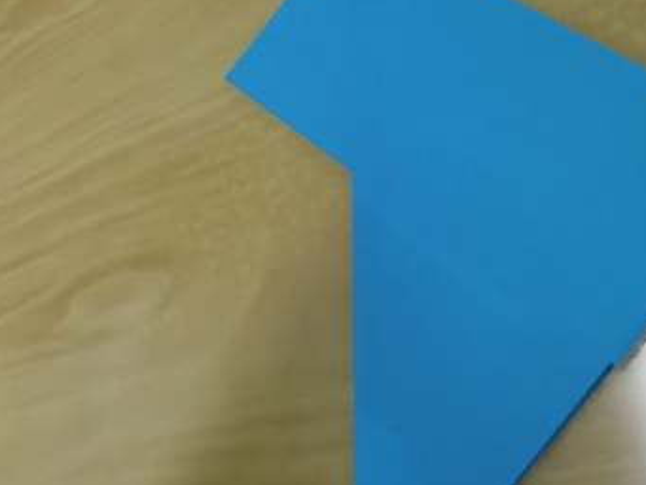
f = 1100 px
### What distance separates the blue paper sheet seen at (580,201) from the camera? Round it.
14 in

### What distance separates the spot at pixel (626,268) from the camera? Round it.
14 in

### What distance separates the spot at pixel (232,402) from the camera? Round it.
16 in

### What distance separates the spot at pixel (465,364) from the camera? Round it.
14 in

